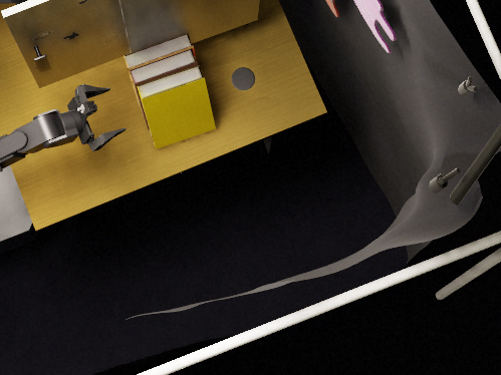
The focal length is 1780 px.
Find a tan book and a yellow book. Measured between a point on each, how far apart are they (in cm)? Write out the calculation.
Tan book: pixel (159, 54), depth ~ 421.5 cm
Yellow book: pixel (185, 110), depth ~ 429.6 cm
Gap in the image plane ~ 14.9 cm
Depth gap = 429.6 - 421.5 = 8.1 cm
Total distance = sqrt(gap in the image plane**2 + depth gap**2) = sqrt(14.9**2 + 8.1**2) = 17.0 cm
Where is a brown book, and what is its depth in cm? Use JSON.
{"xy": [186, 59], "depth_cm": 421.2}
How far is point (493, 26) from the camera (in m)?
5.233
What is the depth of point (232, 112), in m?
4.440
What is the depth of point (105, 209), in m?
5.138
